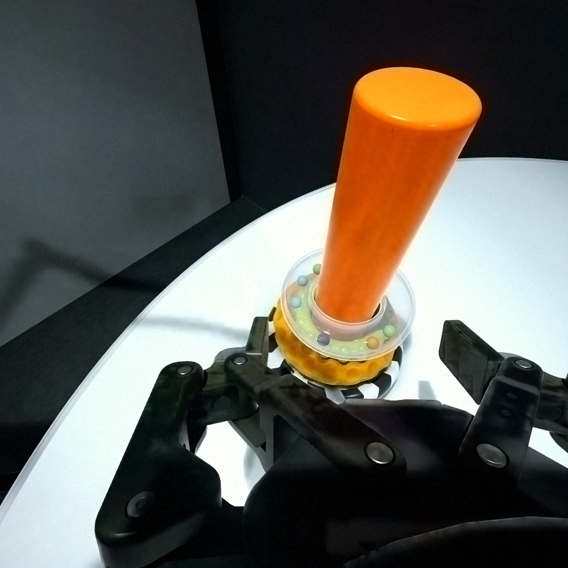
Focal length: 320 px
Question: Check if the clear ring at <346, 336> is closer to camera than the spot at <49, 125>.
Answer: Yes.

Question: Is the orange rod at <414, 150> more in the foreground than the spot at <554, 106>?
Answer: Yes.

Question: From this vantage point, how far off is the spot at <401, 152>? (Unit: inches)
Answer: About 3.8 inches from the camera.

Question: closest to cam between the spot at <166, 396> and the spot at <236, 23>?
Answer: The spot at <166, 396> is closer.

Question: Camera distance of the spot at <315, 491>? (Unit: inches)
Answer: 2.7 inches, roughly.

Question: Camera distance of the spot at <391, 174>? (Unit: inches)
Answer: I'd estimate 4.0 inches.

Question: Determine the distance from the clear ring at <346, 336> to the orange rod at <414, 150>. (Unit: inches)
Answer: Best guess: 4.0 inches.

